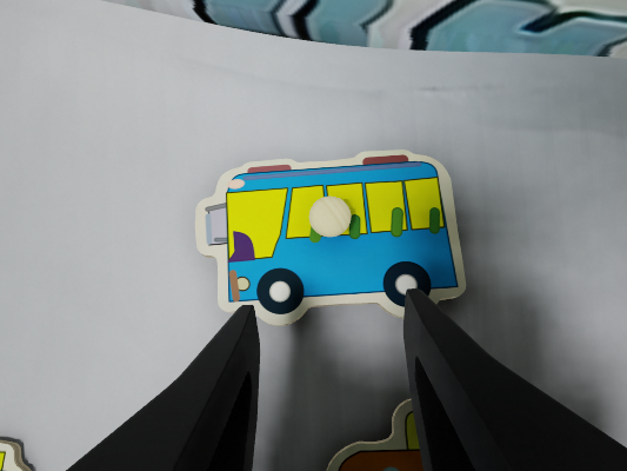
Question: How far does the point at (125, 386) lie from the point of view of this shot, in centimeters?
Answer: 14.7

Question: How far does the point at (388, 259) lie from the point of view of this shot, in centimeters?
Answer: 15.2

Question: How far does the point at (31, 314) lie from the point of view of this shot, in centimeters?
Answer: 15.3

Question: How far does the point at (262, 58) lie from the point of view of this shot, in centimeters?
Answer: 17.6

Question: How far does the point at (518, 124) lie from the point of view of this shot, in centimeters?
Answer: 16.7

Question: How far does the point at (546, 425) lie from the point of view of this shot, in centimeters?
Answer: 6.0

